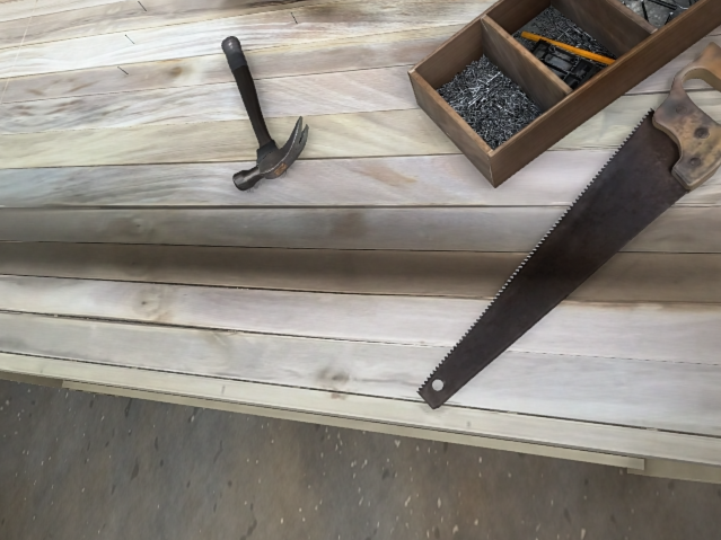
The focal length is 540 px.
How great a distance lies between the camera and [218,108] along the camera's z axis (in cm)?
84.2

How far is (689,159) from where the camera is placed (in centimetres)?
57.9

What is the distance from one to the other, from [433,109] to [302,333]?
31.9cm

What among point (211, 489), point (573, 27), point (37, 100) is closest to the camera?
point (573, 27)

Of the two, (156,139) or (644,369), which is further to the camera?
(156,139)

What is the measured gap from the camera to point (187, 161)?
2.710 ft

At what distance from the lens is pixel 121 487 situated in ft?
6.555

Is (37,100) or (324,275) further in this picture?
(37,100)

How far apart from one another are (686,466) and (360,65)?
0.851m

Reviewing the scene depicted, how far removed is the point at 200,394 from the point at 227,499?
1367mm

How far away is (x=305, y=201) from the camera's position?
73.7 cm

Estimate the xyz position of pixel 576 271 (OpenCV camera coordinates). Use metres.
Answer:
(0.233, 0.002, 0.588)

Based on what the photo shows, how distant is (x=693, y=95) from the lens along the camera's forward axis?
24.49 inches

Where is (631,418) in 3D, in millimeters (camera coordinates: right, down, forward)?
(265, 146, 527)

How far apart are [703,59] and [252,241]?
1.893 feet

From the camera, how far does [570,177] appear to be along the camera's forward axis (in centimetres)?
63.4

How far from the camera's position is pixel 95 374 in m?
0.749
